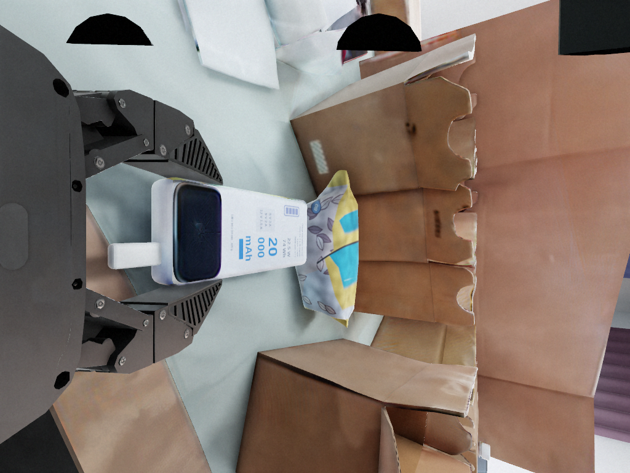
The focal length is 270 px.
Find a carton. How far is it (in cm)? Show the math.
Pixel: (362, 128)
Edges: (308, 171), (472, 109)
Span in pixels = sqrt((472 - 308)^2 + (171 - 109)^2) = 175 px
Real span: about 19.2 cm
Distance from the camera = focal length * real span / span in pixels = 270 * 19.2 / 175 = 29.6 cm
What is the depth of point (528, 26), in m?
0.374
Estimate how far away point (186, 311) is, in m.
0.146
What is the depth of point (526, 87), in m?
0.404
